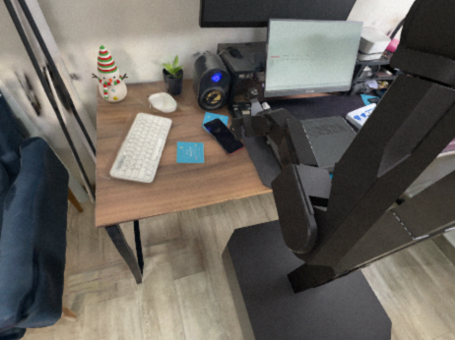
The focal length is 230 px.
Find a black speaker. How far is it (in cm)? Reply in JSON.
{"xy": [209, 64], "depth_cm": 81.3}
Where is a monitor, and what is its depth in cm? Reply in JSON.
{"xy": [329, 54], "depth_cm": 88.2}
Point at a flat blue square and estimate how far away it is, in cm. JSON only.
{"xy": [197, 149], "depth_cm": 79.6}
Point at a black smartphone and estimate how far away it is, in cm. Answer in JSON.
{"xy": [223, 134], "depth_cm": 84.2}
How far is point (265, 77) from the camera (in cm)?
83.3
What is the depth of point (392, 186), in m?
0.330
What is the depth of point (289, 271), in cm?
108.9
